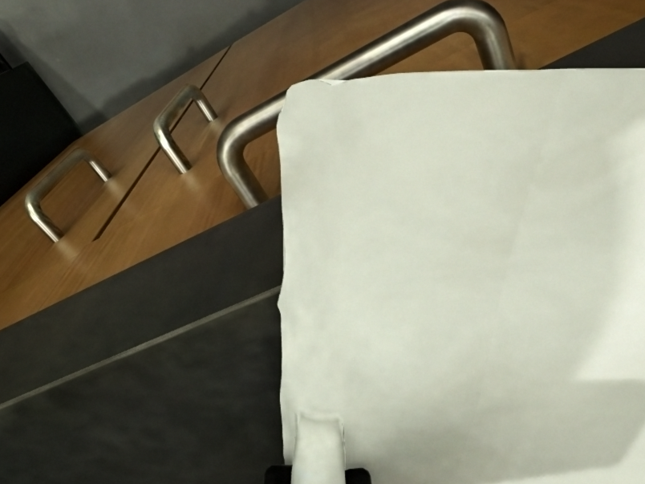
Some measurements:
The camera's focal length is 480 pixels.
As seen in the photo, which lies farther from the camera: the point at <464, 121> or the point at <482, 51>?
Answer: The point at <482, 51>.
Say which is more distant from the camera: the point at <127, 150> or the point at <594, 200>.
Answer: The point at <127, 150>.
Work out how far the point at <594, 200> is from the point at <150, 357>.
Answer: ~81 mm.
